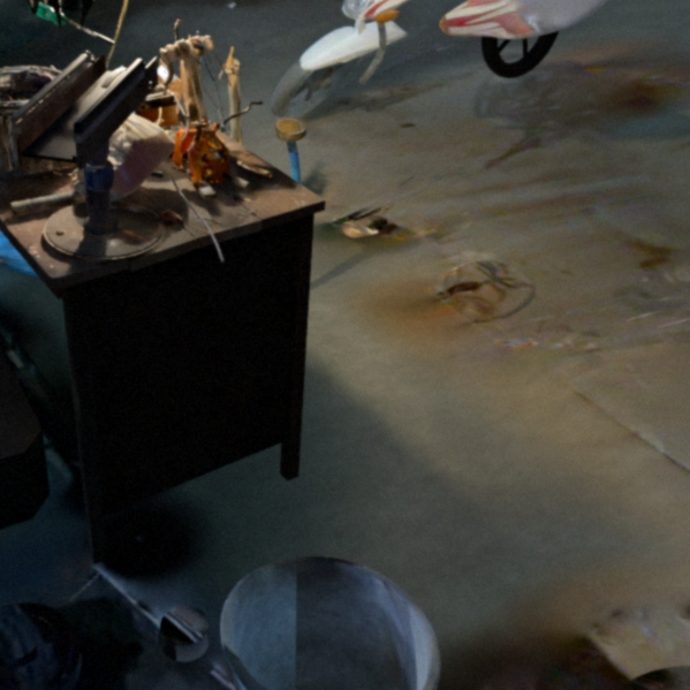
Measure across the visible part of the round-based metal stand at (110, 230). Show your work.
Actual size ≈ 24.6 cm
Edge pixels: (42, 230), (165, 230)
Size in the image = 165 − 42 = 123 px
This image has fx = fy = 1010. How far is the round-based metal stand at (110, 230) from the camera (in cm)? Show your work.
Distance = focal length × actual size ÷ size in the image = 1010 × 24.6 ÷ 123 = 202.0 cm
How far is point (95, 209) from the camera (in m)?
2.010
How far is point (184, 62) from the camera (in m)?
2.300
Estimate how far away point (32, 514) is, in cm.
240.1
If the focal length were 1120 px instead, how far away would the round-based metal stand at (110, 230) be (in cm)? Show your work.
Distance = focal length × actual size ÷ size in the image = 1120 × 24.6 ÷ 123 = 224.0 cm
